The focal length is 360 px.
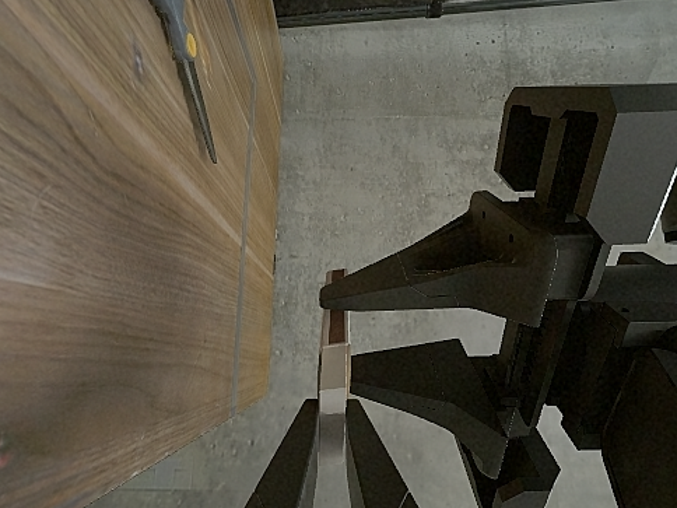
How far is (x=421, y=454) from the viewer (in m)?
0.624

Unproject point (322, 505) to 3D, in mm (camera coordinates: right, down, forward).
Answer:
(-28, 437, 600)

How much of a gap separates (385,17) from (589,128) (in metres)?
0.821

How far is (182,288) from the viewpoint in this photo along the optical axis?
0.979ft

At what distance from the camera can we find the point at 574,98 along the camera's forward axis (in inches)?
3.93

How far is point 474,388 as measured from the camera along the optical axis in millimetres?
153

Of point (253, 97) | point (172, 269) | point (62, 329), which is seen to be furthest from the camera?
point (253, 97)

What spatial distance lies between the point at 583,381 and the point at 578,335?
1.8 centimetres

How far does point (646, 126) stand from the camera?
8.6 centimetres

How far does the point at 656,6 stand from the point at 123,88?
121.4 cm

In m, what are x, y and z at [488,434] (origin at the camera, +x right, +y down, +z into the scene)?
(0.058, 0.070, 0.136)

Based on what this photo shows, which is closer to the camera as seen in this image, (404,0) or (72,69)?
(72,69)

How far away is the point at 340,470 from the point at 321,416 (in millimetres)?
611

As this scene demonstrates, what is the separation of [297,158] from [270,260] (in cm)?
24.2

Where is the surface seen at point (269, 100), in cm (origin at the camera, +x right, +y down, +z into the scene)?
(-12.8, -28.2, 66.7)

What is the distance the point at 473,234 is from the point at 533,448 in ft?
0.339

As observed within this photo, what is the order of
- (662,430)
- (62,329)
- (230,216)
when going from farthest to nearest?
(230,216) → (62,329) → (662,430)

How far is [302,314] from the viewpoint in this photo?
68.6 centimetres

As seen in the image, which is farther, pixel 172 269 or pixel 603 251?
pixel 172 269

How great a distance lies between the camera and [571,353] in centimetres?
14.1

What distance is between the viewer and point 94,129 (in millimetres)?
194

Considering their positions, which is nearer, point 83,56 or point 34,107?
point 34,107

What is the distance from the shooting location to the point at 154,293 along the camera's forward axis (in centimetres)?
25.3
